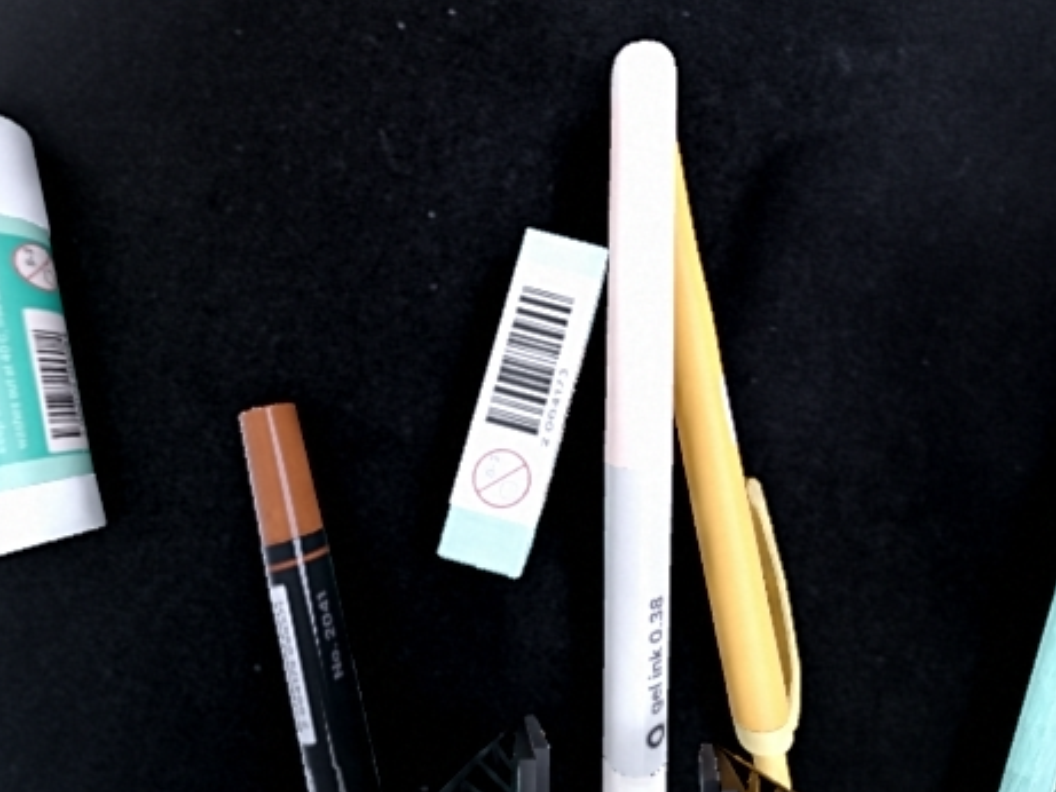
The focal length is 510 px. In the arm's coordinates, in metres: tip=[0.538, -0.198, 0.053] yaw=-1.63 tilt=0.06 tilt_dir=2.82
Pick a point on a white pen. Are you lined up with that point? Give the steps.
White pen: pixel (640, 754)
Spot straight below the gripper: (586, 703)
Offset right in the picture: about 0.009 m
Offset up in the picture: about 0.000 m
Picture right, in the arm's axes = (cos(yaw), sin(yaw)) = (cos(-1.63), sin(-1.63)) = (-0.059, -0.998)
Picture up, in the arm's axes = (-sin(yaw), cos(yaw)) = (0.998, -0.059)
Move = offset right * picture right + offset up * picture up = 0.009 * (-0.059, -0.998) + 0.000 * (0.998, -0.059) = (-0.001, -0.009) m
Goal = tip + move = (0.538, -0.198) + (-0.001, -0.009) = (0.537, -0.207) m
Length of the move = sqrt((-0.001)^2 + (-0.009)^2) = 0.009 m
Lined up (within 0.02 m)? 0.009 < 0.02, so yes
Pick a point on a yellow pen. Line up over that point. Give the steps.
Yellow pen: pixel (775, 667)
Spot straight below the gripper: (586, 703)
Offset right in the picture: about 0.033 m
Offset up in the picture: about 0.013 m
Picture right, in the arm's axes = (cos(yaw), sin(yaw)) = (cos(-1.63), sin(-1.63)) = (-0.059, -0.998)
Picture up, in the arm's axes = (-sin(yaw), cos(yaw)) = (0.998, -0.059)
Move = offset right * picture right + offset up * picture up = 0.033 * (-0.059, -0.998) + 0.013 * (0.998, -0.059) = (0.011, -0.034) m
Goal = tip + move = (0.538, -0.198) + (0.011, -0.034) = (0.549, -0.232) m
Length of the move = sqrt(0.011^2 + (-0.034)^2) = 0.036 m
Lined up already (within 0.02 m)? 0.036 >= 0.02, so no
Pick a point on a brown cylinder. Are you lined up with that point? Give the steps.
Brown cylinder: pixel (285, 479)
Spot straight below the gripper: (586, 703)
Offset right in the picture: about -0.055 m
Offset up in the picture: about 0.045 m
Picture right, in the arm's axes = (cos(yaw), sin(yaw)) = (cos(-1.63), sin(-1.63)) = (-0.059, -0.998)
Picture up, in the arm's axes = (-sin(yaw), cos(yaw)) = (0.998, -0.059)
Move = offset right * picture right + offset up * picture up = -0.055 * (-0.059, -0.998) + 0.045 * (0.998, -0.059) = (0.048, 0.052) m
Goal = tip + move = (0.538, -0.198) + (0.048, 0.052) = (0.586, -0.146) m
Length of the move = sqrt(0.048^2 + 0.052^2) = 0.071 m
Lined up (within 0.02 m)? 0.071 >= 0.02, so no
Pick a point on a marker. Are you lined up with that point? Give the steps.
Marker: pixel (296, 571)
Spot straight below the gripper: (586, 703)
Offset right in the picture: about -0.052 m
Offset up in the picture: about 0.029 m
Picture right, in the arm's axes = (cos(yaw), sin(yaw)) = (cos(-1.63), sin(-1.63)) = (-0.059, -0.998)
Picture up, in the arm's axes = (-sin(yaw), cos(yaw)) = (0.998, -0.059)
Move = offset right * picture right + offset up * picture up = -0.052 * (-0.059, -0.998) + 0.029 * (0.998, -0.059) = (0.032, 0.050) m
Goal = tip + move = (0.538, -0.198) + (0.032, 0.050) = (0.570, -0.148) m
Length of the move = sqrt(0.032^2 + 0.050^2) = 0.059 m
Lined up (within 0.02 m)? 0.059 >= 0.02, so no
